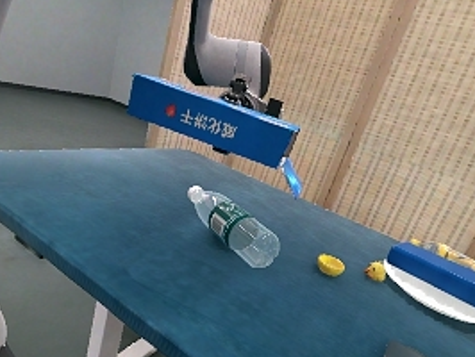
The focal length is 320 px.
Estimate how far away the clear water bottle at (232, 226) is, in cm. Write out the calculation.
Physical span: about 6.2 cm
Edge pixels: (221, 240), (246, 211)
Apparent span = sqrt((246 - 221)^2 + (240 - 211)^2) = 38 px
Depth = focal length * physical span / apparent span = 320 * 6.2 / 38 = 52.2 cm
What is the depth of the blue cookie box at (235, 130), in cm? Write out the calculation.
Physical span: about 23.2 cm
Edge pixels: (134, 79), (290, 159)
Apparent span = sqrt((290 - 134)^2 + (159 - 79)^2) = 175 px
Depth = focal length * physical span / apparent span = 320 * 23.2 / 175 = 42.4 cm
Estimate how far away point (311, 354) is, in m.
0.361
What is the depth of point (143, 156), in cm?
90.6
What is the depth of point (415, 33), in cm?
100.1
